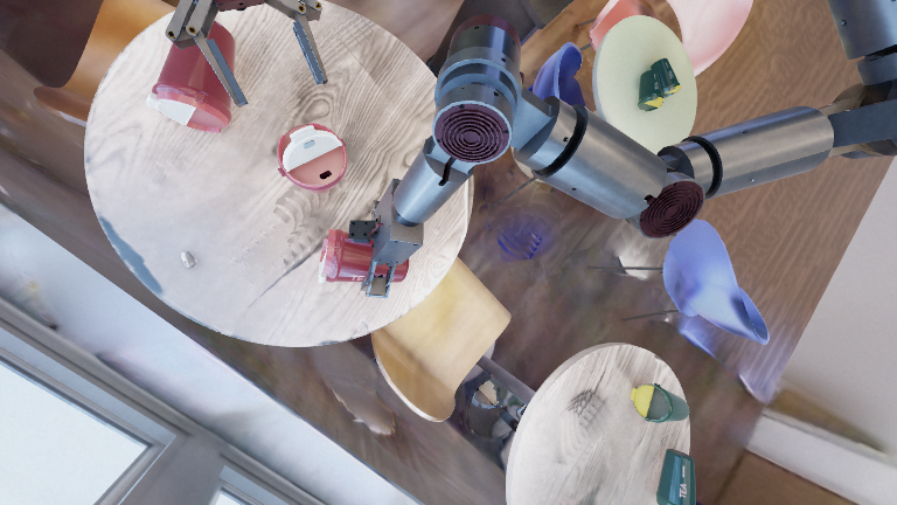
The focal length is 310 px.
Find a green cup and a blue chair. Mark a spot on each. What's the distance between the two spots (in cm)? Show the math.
Green cup: at (648, 91), depth ≈ 122.4 cm
Blue chair: at (701, 250), depth ≈ 155.1 cm
Offset across the image ≈ 78.3 cm
Depth offset = 155.1 − 122.4 = 32.7 cm
Straight-line distance = √(offset across the image² + depth offset²) = √(78.3² + 32.7²) = 84.9 cm
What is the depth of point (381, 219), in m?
0.400
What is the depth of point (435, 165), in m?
0.268
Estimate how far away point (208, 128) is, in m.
0.474
